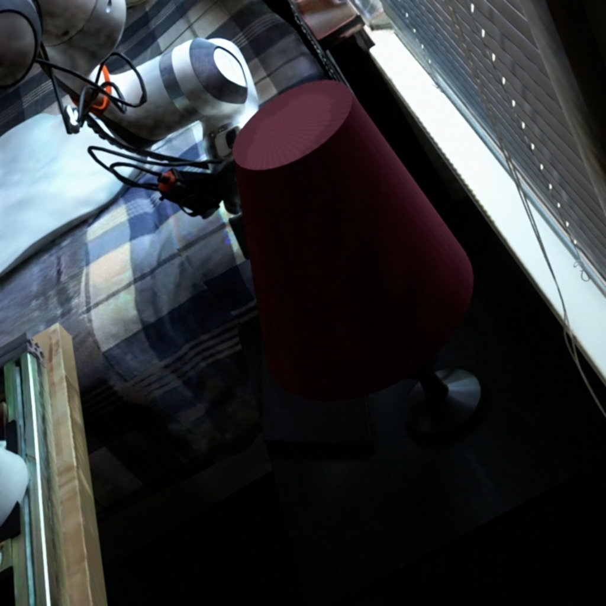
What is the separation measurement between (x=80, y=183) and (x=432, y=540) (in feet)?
3.167

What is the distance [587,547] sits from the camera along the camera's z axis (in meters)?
1.672

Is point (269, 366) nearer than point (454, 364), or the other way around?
point (269, 366)

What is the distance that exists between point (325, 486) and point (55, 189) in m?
0.834

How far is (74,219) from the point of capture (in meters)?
1.703

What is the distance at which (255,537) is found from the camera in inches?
79.41

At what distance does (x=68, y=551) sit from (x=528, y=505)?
1.603 feet

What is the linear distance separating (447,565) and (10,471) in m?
0.818

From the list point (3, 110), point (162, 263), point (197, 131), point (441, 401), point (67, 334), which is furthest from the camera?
point (3, 110)

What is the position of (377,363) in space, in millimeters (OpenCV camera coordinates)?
(66, 54, 920)

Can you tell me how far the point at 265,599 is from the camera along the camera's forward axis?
1.906 metres

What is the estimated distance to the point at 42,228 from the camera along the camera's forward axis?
1.697 m

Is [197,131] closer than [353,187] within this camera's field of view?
No

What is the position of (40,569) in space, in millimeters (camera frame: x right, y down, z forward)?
(-264, 269, 1042)

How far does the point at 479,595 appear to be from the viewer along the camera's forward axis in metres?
1.601

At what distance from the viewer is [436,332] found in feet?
3.035

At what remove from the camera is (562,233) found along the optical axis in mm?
885
